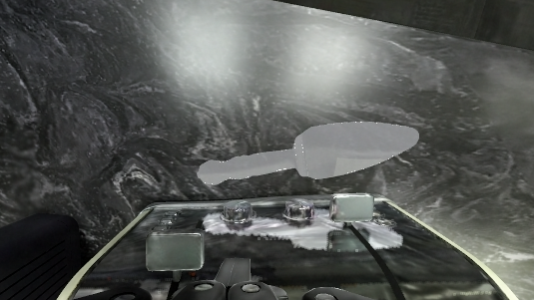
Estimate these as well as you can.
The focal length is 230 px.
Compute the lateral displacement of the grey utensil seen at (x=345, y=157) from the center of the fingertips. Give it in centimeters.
right 10.9 centimeters
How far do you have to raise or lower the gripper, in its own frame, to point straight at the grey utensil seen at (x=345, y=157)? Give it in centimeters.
up 8.1 centimeters
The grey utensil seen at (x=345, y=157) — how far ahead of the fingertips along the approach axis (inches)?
~5.6 inches
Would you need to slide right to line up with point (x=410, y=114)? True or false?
true
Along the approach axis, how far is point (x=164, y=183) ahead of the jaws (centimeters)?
~15.5 centimeters
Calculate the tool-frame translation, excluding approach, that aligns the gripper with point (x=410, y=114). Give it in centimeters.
right 17.7 centimeters, up 12.7 centimeters
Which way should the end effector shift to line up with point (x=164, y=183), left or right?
left
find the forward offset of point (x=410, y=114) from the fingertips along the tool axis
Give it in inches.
~5.3 inches
